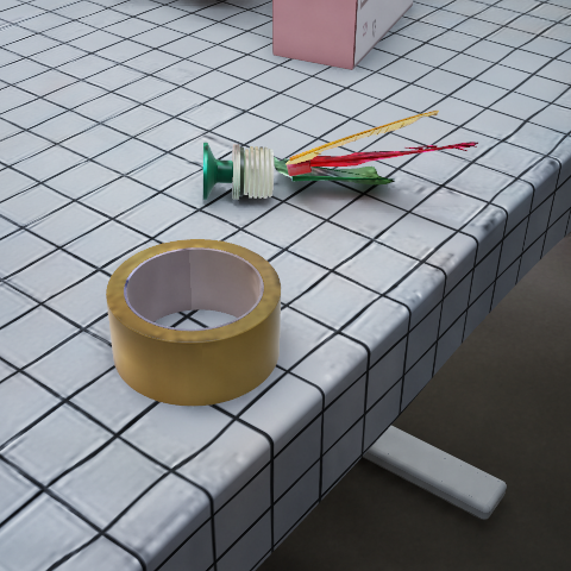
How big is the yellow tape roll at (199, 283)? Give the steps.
Real span ≈ 9.2 cm
Opposite edges: (109, 322), (280, 322)
Apparent span = 280 - 109 = 171 px
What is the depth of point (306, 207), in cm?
66.9
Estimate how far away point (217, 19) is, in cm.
96.6
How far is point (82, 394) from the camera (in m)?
0.507
